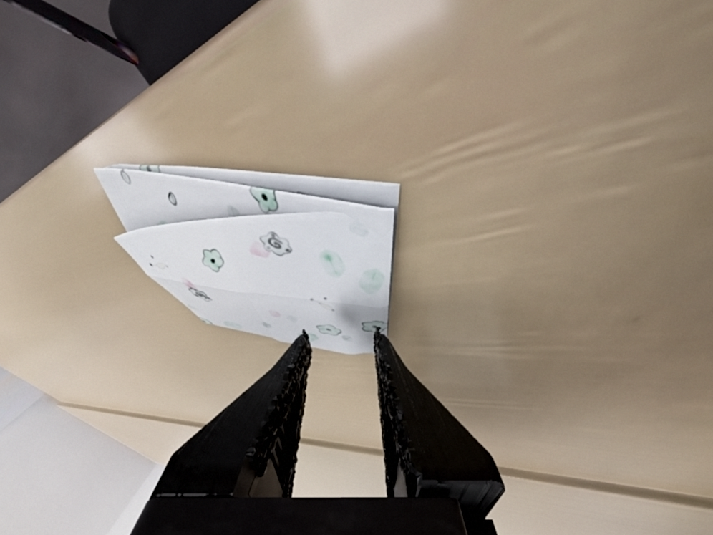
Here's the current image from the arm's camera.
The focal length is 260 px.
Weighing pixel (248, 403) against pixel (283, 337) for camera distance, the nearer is pixel (248, 403).
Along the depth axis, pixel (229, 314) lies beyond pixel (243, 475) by 0.15 m.
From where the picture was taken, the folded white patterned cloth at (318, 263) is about 0.15 m away.
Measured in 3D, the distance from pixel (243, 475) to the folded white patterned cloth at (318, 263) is 0.10 m.
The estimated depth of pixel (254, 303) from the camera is 0.18 m.
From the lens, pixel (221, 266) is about 0.16 m away.
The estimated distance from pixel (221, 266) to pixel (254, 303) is 0.04 m.
